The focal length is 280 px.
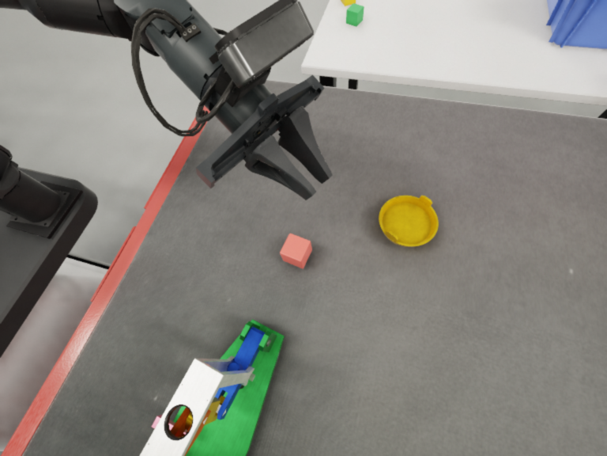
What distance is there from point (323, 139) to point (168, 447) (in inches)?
19.57

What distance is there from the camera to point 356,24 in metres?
0.784

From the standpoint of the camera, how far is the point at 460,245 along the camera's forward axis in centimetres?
43.1

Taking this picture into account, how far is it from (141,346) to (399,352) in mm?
368

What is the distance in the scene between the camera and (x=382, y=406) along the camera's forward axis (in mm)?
352

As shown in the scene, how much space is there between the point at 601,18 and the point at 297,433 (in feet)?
3.317

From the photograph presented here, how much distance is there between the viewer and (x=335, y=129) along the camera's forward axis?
1.819 feet

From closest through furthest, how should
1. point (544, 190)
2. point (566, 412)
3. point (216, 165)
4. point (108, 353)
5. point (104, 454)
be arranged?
point (216, 165)
point (566, 412)
point (104, 454)
point (108, 353)
point (544, 190)

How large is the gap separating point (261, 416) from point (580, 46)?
103.6cm

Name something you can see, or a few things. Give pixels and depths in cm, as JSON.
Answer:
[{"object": "pan", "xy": [418, 223], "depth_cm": 43.7}, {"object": "red block", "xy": [299, 252], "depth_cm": 40.9}, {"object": "green block", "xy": [351, 12], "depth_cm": 76.7}, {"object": "white toy", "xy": [162, 443], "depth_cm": 23.3}]

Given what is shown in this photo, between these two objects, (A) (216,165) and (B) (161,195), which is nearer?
(A) (216,165)

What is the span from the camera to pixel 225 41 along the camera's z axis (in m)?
0.189

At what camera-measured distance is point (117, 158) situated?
1645mm

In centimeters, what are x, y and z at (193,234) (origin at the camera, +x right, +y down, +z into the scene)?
(-19.1, 1.2, 48.3)

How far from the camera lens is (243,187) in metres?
0.516

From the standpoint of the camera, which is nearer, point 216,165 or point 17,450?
point 216,165

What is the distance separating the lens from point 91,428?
14.58 inches

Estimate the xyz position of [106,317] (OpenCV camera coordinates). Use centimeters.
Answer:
(-30.6, 13.9, 43.4)
